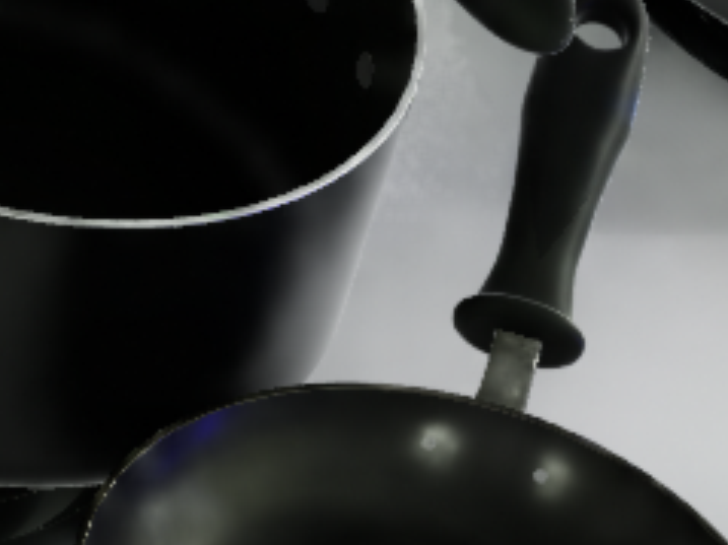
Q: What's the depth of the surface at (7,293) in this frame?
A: around 191 cm
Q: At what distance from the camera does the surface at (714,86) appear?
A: around 221 cm
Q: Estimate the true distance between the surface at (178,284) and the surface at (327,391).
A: around 8 cm
